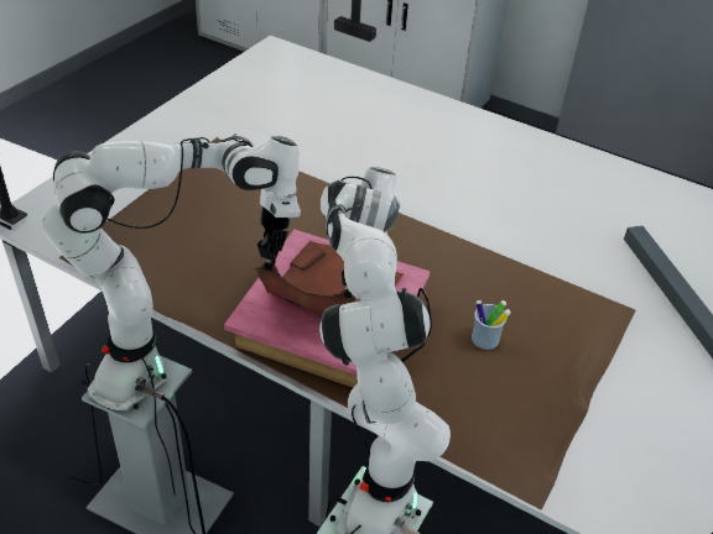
> Say the depth of the spot at pixel (104, 229). I need it in feet. No need to be exact. Answer in JSON.
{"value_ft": 9}
> Identify whichever of the spot at pixel (116, 184) and the spot at pixel (108, 406) lies farther from the camera. Answer in JSON.
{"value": "spot at pixel (108, 406)"}
> What distance is the spot at pixel (76, 371) from the camera at? I need it in feet. No need to be exact. Answer in JSON.
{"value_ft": 11}
> How much distance separates the camera from the spot at pixel (267, 184)? I need it in feet. No need to be exact. Answer in JSON.
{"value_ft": 7}
> What distance is the spot at pixel (483, 281) from the camera at? I need it in feet. No need to be exact. Answer in JSON.
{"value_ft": 9}
> Measure the spot at pixel (483, 281) to the spot at pixel (199, 356), straight line. I need it in feet. No need to be exact. Answer in JSON.
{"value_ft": 4}
> How far does the spot at pixel (199, 356) lie from the point of view of this shot? I need it in feet. No need to be exact. Answer in JSON.
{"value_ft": 11}
